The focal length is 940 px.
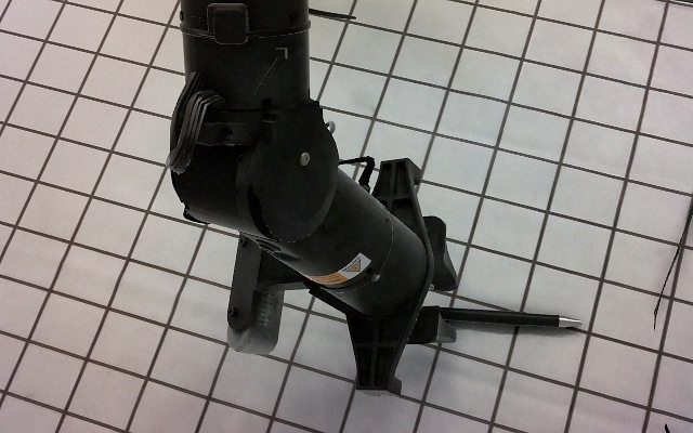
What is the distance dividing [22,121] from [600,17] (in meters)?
0.458

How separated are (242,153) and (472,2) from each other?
0.383m

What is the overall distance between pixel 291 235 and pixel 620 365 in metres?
0.296

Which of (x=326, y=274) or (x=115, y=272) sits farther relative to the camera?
(x=115, y=272)

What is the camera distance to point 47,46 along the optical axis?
2.520 ft

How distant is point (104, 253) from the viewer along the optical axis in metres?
0.693

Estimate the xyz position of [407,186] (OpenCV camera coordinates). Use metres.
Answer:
(0.038, -0.018, 0.578)

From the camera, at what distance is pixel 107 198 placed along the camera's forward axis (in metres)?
0.710

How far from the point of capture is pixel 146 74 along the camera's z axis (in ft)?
2.454

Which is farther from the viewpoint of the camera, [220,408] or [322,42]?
[322,42]

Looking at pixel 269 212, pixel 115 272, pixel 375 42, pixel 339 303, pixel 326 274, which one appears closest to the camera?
pixel 269 212

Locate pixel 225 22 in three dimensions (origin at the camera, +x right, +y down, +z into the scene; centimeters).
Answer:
(-5.0, -8.0, 39.0)

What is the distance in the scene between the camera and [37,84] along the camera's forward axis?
29.72 inches

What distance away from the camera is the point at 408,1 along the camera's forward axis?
2.455ft

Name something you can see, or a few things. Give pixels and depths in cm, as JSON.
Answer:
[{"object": "black pen", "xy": [508, 315], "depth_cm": 63.5}]

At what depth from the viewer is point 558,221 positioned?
665mm

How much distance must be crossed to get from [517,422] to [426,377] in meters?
0.066

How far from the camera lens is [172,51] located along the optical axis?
0.754 m
